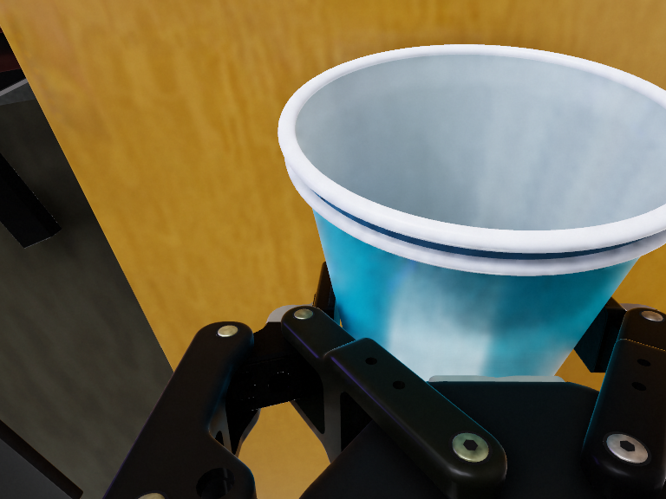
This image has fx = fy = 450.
Need depth of the blue cup at (488, 209) from the camera.
A) 6.5 inches
B) 4.6 inches
C) 13.3 inches
D) 9.3 inches
A)
I'd like the distance from the camera to the surface at (27, 66).
A) 4.0 inches
B) 7.3 inches
B)
Give me the range from the camera to the surface at (231, 35).
A) 6.9 inches
B) 14.2 inches
C) 29.3 inches
D) 60.5 inches
A)
which is nearer, the surface at (545, 479) or the surface at (655, 324)
A) the surface at (545, 479)
B) the surface at (655, 324)
A)
How far back from the lens is the surface at (628, 197)?
A) 3.1 inches
B) 4.5 inches
C) 6.7 inches
B)
